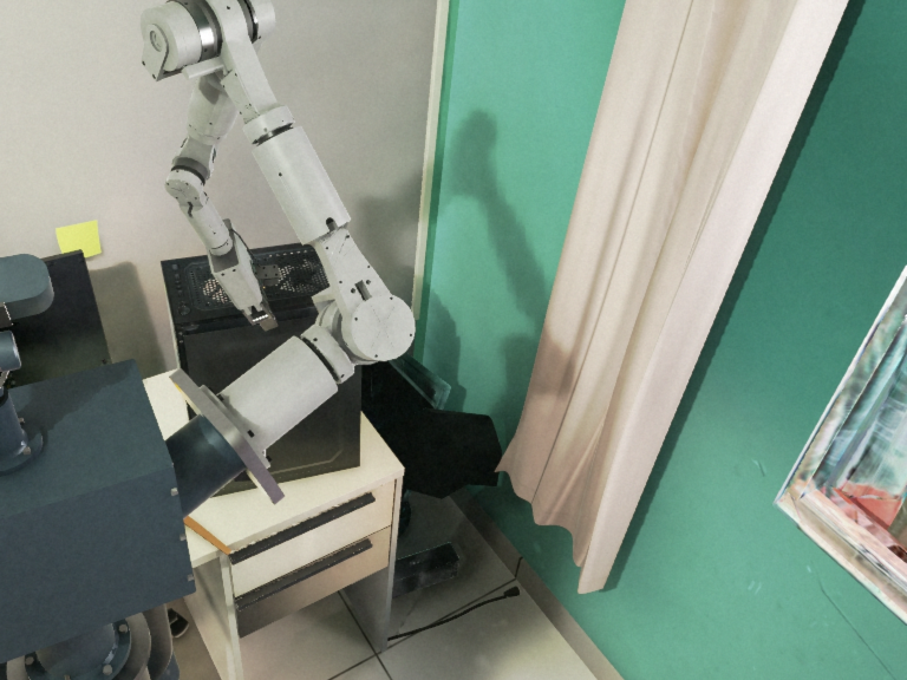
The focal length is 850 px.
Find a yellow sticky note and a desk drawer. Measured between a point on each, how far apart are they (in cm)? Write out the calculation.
Yellow sticky note: at (65, 236), depth ≈ 162.7 cm
Desk drawer: at (282, 599), depth ≈ 178.2 cm
Difference across the image ≈ 84.0 cm
Depth difference = 178.2 − 162.7 = 15.5 cm
Straight-line distance = √(difference across the image² + depth difference²) = √(84.0² + 15.5²) = 85.4 cm
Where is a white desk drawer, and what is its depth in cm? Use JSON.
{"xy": [281, 546], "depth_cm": 166.0}
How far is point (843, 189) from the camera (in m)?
1.21
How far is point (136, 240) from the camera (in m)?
1.72
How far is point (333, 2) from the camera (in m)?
1.65
